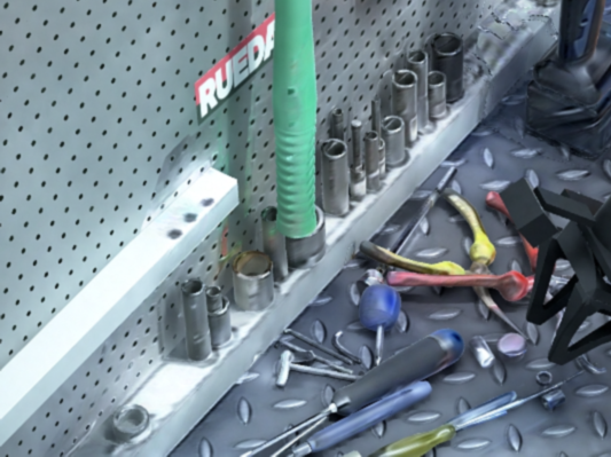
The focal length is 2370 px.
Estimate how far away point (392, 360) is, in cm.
183.2
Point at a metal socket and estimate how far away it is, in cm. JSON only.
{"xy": [360, 191], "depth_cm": 193.1}
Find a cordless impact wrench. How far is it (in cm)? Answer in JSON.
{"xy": [582, 116], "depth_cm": 198.5}
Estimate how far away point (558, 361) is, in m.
1.760
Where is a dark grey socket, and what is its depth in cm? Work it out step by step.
Pixel: (446, 55)
Opposite edges: (431, 65), (462, 67)
Apparent size = sqrt((462 - 431)^2 + (67 - 65)^2) = 31 px
Physical size: about 2.7 cm
Depth = focal length * physical size / apparent size = 2370 * 2.7 / 31 = 206.4 cm
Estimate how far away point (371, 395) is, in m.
1.820
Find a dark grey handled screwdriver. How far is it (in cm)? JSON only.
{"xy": [431, 355], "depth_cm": 183.5}
